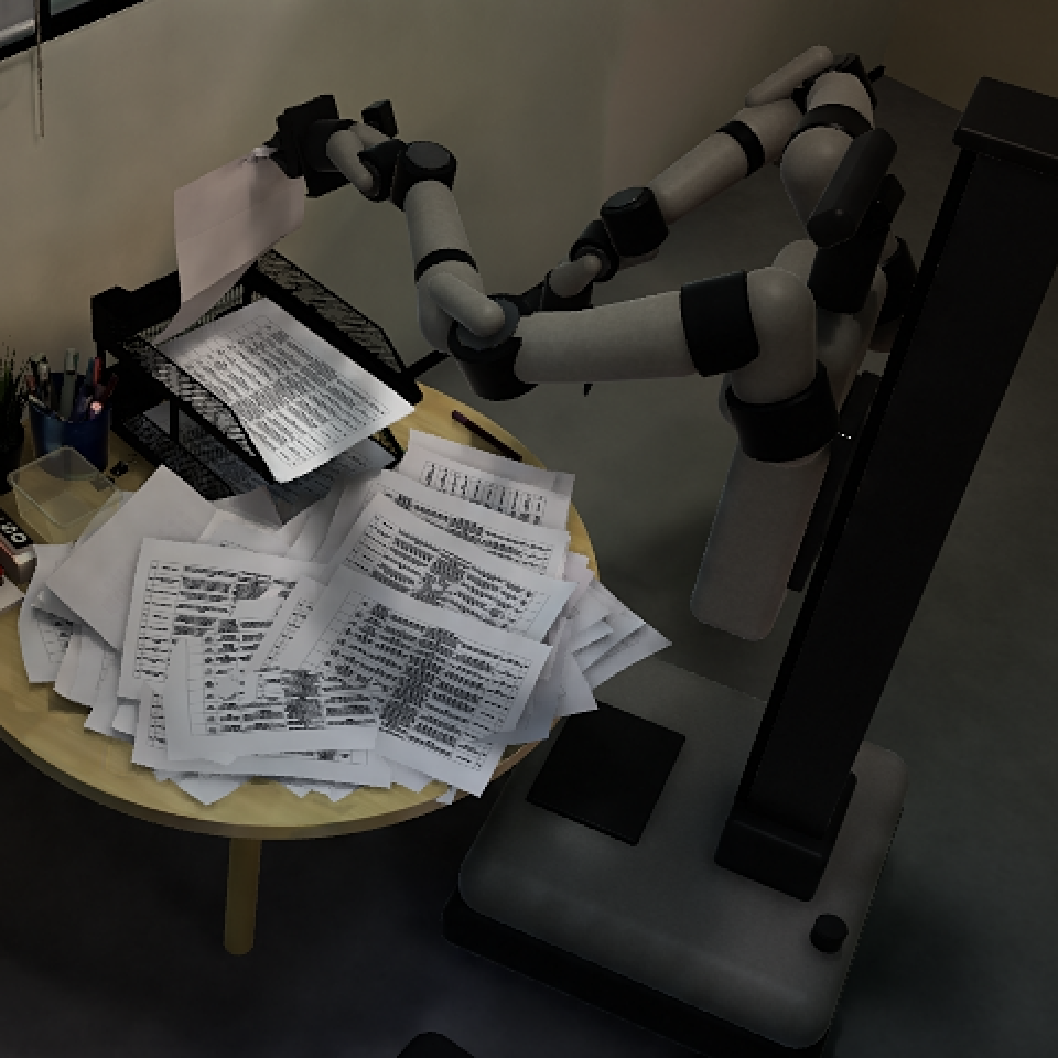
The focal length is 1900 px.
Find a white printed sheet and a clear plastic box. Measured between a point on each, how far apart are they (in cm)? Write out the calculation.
White printed sheet: pixel (219, 230), depth ~ 218.6 cm
Clear plastic box: pixel (58, 499), depth ~ 231.7 cm
Offset in the image plane ~ 37.4 cm
Depth offset = 231.7 - 218.6 = 13.1 cm
Straight-line distance = sqrt(offset in the image plane**2 + depth offset**2) = sqrt(37.4**2 + 13.1**2) = 39.6 cm
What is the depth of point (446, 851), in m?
2.55
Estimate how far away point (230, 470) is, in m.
2.37
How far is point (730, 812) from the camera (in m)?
2.29
